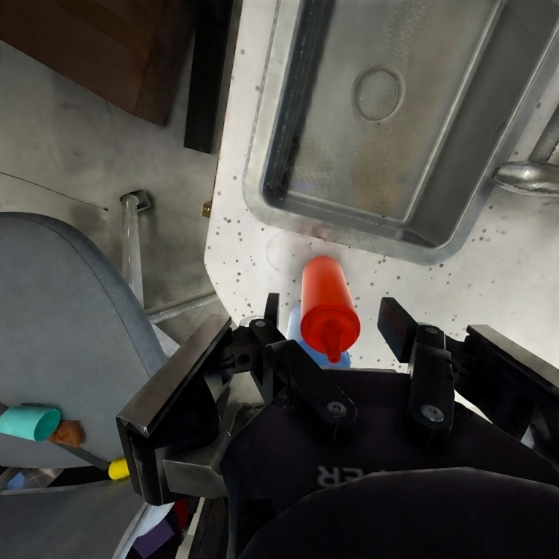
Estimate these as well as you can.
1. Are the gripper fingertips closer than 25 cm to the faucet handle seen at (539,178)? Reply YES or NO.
YES
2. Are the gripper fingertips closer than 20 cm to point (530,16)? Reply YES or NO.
NO
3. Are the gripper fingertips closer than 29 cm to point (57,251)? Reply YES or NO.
NO
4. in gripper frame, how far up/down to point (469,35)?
up 18.7 cm
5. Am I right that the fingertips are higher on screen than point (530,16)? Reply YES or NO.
NO
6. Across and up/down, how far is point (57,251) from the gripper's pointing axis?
left 33.9 cm, down 1.9 cm
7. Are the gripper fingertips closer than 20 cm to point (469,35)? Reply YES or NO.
NO
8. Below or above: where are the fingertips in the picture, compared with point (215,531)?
above
